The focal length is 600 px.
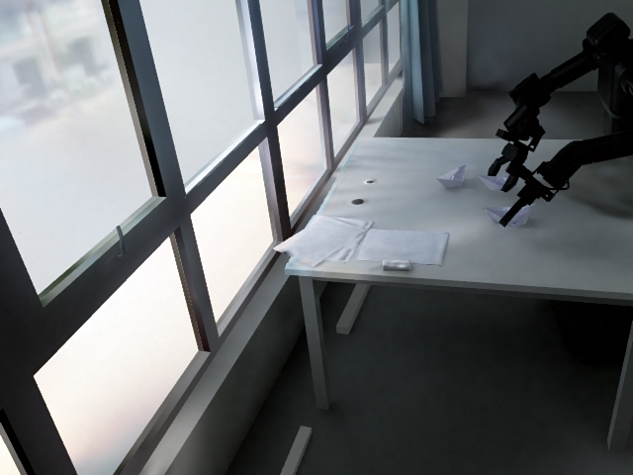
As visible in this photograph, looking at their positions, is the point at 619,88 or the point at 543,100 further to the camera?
the point at 543,100

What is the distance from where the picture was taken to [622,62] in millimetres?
2016

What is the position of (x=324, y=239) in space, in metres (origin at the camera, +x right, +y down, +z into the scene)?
(0.031, 0.009, 2.217)

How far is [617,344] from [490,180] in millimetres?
843

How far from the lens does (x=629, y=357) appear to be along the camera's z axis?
193.1 centimetres

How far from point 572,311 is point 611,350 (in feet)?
0.79

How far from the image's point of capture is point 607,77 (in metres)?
2.11

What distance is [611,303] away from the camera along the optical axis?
73.20 inches

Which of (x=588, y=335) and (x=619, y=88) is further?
(x=588, y=335)

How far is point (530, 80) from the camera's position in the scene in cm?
242.6

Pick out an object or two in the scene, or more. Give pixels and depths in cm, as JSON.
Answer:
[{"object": "pale lavender paper boat", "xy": [495, 183], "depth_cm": 231.7}, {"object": "single white paper sheet", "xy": [400, 241], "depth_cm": 215.8}, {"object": "small white block", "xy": [405, 263], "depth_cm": 199.6}]

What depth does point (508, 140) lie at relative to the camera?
7.171 feet

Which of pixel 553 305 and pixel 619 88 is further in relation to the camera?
pixel 553 305

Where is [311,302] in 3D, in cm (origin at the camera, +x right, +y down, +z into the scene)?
(-2.0, 23.7, 218.6)

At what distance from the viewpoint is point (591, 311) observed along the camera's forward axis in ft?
7.68

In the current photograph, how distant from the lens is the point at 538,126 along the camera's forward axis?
7.300 ft

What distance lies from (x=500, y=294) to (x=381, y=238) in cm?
47.0

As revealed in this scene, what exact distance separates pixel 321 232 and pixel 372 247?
0.748 ft
